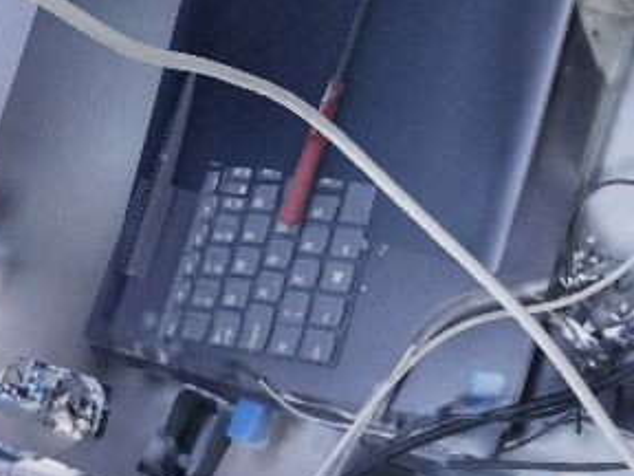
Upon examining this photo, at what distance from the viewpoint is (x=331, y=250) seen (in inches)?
37.20

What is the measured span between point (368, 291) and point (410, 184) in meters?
0.061

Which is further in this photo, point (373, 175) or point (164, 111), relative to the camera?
point (164, 111)

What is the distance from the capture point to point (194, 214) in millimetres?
992

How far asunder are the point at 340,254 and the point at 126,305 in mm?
133

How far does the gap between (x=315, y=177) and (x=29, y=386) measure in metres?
0.193

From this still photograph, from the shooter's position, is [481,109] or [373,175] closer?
[373,175]

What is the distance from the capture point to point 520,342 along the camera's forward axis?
0.881 metres

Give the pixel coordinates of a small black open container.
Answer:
[179,463]

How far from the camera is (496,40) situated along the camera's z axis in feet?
3.064

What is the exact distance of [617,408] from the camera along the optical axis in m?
0.858

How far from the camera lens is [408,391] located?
0.900 meters

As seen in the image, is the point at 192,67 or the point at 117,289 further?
the point at 117,289

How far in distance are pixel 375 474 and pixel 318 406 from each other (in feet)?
0.199

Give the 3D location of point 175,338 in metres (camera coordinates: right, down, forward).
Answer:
(-0.077, 0.055, 0.973)

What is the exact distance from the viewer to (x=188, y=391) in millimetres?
954

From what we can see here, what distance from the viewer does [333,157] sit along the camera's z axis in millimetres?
962

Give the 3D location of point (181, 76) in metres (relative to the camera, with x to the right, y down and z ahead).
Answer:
(-0.078, -0.093, 1.024)
